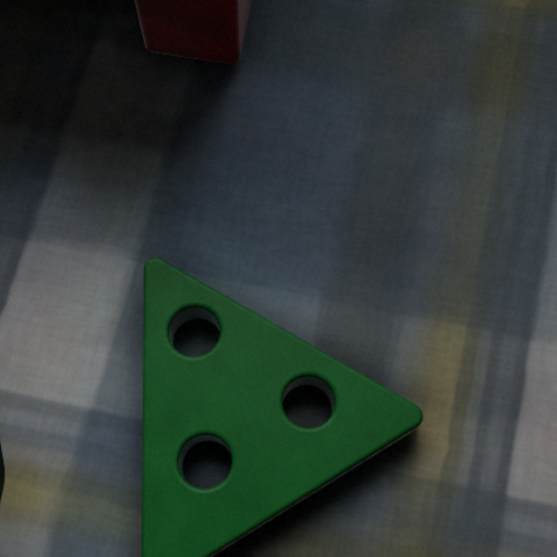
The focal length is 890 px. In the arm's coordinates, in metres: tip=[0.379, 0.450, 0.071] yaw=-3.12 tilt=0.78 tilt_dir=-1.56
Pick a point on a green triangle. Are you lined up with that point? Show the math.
Green triangle: pixel (228, 410)
Spot straight below the gripper: (290, 480)
Error right in the picture ~ -0.010 m
Error up in the picture ~ 0.010 m
Picture right, in the arm's axes = (cos(yaw), sin(yaw)) = (cos(-3.12), sin(-3.12)) = (-1.000, -0.022)
Picture up, in the arm's axes = (-sin(yaw), cos(yaw)) = (0.022, -1.000)
Move = error right * picture right + error up * picture up = -0.010 * (-1.000, -0.022) + 0.010 * (0.022, -1.000) = (0.010, -0.010) m
Target = tip + move = (0.379, 0.450) + (0.010, -0.010) = (0.389, 0.440) m
Distance to move = sqrt(0.010**2 + (-0.010)**2) = 0.014 m
Lined up (within 0.02 m)? 0.014 < 0.02, so yes
